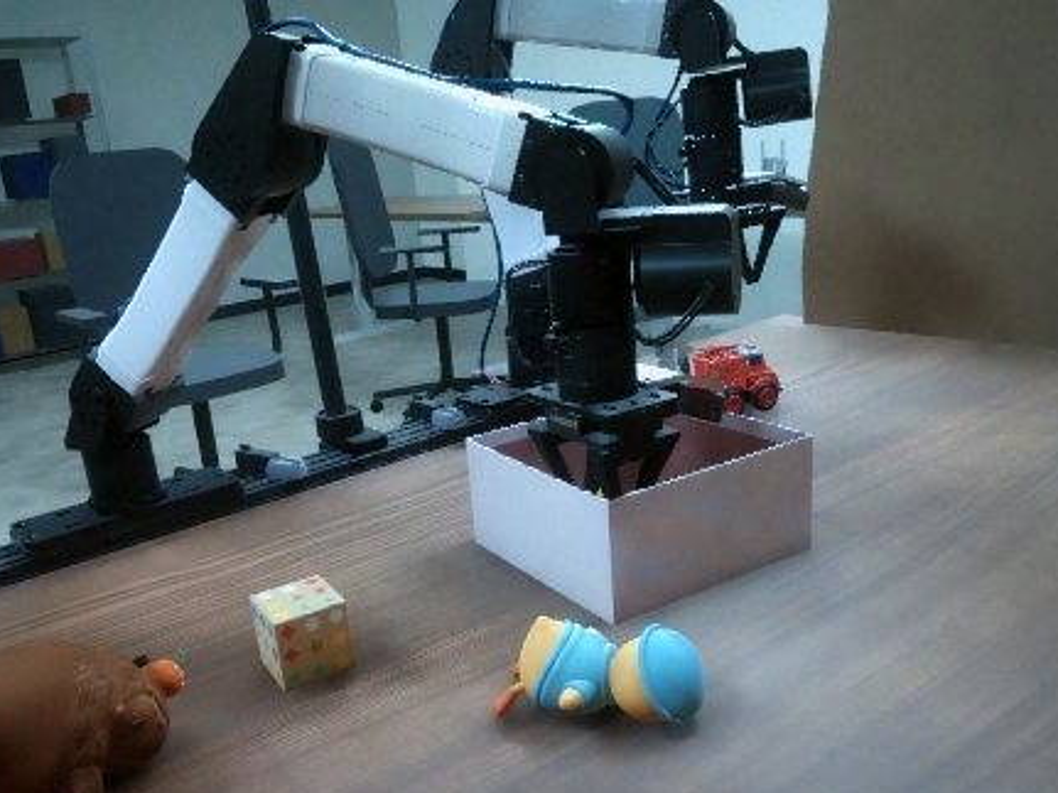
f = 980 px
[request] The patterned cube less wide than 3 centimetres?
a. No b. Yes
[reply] a. No
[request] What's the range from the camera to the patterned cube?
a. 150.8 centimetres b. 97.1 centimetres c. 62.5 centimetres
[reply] c. 62.5 centimetres
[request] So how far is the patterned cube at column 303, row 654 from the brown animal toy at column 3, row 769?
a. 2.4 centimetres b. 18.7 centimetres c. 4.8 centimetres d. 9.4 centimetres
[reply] b. 18.7 centimetres
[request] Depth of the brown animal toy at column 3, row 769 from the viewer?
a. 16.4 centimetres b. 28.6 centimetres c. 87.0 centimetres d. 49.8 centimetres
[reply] d. 49.8 centimetres
